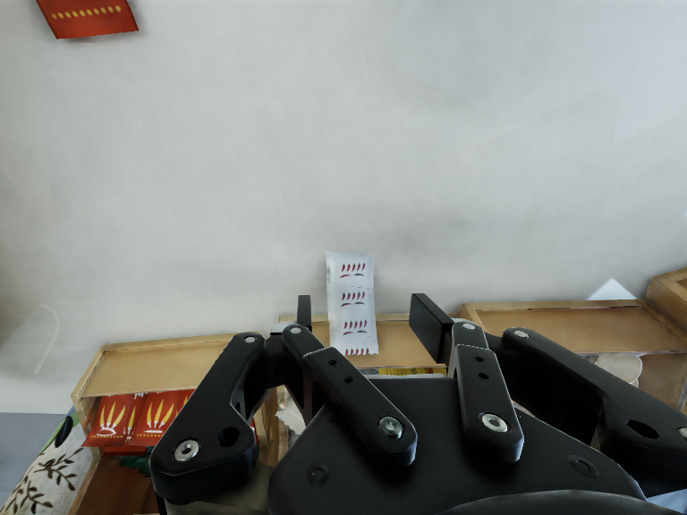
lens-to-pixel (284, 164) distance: 16 cm
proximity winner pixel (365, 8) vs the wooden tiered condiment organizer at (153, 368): Pixel (365, 8)
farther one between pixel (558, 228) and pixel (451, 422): Pixel (558, 228)
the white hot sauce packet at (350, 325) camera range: 22 cm
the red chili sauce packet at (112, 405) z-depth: 23 cm
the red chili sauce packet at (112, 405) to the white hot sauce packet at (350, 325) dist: 23 cm
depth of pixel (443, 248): 22 cm
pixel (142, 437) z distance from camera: 21 cm
